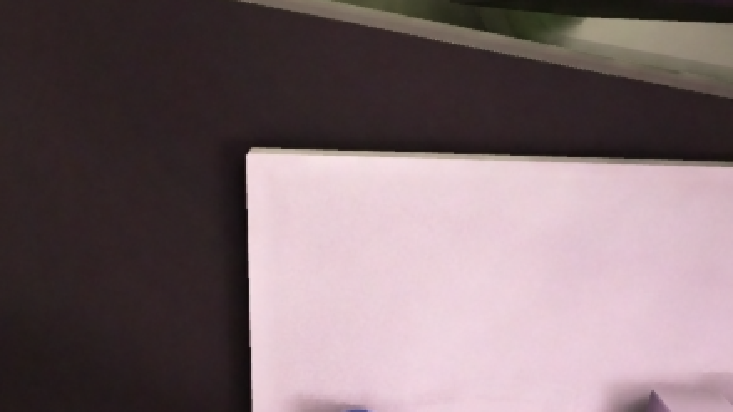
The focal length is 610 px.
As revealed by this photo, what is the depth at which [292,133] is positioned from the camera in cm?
15.0

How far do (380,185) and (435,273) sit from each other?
0.03m

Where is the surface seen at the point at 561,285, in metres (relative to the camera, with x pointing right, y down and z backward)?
(0.050, 0.021, -0.158)

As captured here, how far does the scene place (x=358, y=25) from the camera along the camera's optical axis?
144mm

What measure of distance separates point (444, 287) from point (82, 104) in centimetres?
10.1

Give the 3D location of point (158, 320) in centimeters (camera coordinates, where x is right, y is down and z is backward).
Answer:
(-5.8, 3.2, -16.4)

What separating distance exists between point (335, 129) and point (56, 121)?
0.227ft

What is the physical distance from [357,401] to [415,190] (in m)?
0.06

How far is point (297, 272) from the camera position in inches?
6.08

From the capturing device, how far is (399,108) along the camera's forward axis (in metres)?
0.15

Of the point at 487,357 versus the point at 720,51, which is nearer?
the point at 487,357

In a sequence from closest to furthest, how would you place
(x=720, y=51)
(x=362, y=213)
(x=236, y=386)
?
(x=362, y=213) < (x=236, y=386) < (x=720, y=51)

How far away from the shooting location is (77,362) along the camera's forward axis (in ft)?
0.55

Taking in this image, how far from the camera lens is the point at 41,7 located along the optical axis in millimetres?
139

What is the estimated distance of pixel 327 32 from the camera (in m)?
0.14

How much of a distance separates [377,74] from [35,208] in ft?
0.31

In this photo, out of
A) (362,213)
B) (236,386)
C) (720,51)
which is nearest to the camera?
(362,213)

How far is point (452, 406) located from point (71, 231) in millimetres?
114

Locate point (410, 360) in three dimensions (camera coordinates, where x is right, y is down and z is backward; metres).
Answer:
(0.012, 0.042, -0.164)

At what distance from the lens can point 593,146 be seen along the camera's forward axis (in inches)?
6.07

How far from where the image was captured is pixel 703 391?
16.9 centimetres
